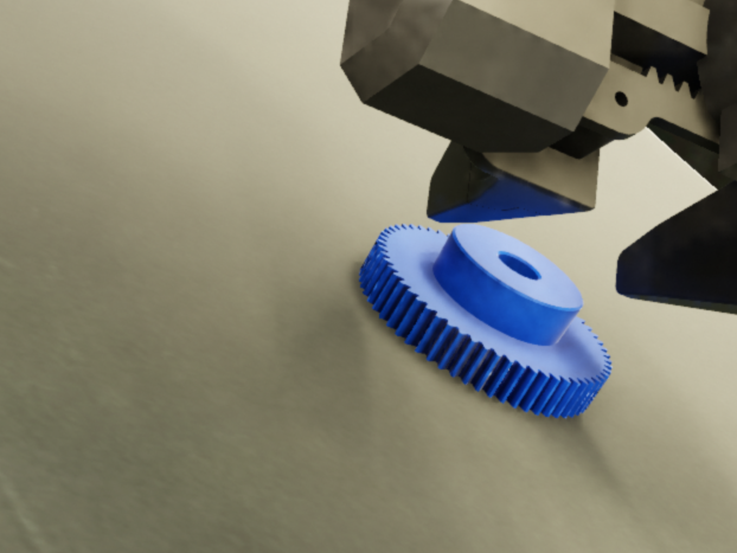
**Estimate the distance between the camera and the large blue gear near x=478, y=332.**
Approx. 45.0 cm

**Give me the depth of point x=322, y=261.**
Approx. 46.8 cm

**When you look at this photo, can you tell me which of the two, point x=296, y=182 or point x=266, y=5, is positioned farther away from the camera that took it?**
Point x=266, y=5

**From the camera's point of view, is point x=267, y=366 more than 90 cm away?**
No

